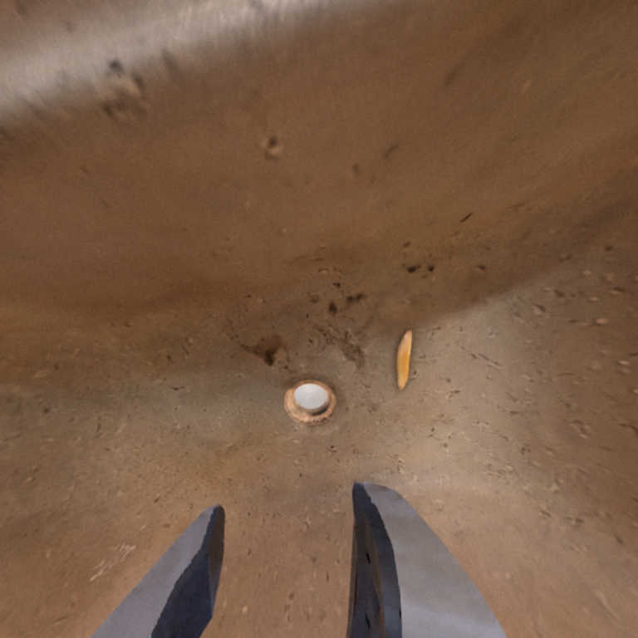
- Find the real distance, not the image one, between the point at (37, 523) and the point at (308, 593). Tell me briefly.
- Roughly 9.7 in.
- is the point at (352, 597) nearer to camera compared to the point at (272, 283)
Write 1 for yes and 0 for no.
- 1
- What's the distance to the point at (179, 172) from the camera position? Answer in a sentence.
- The depth is 2.8 in.
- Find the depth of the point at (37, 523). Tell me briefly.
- 7.8 in, roughly.
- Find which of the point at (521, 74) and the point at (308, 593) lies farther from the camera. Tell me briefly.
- the point at (308, 593)
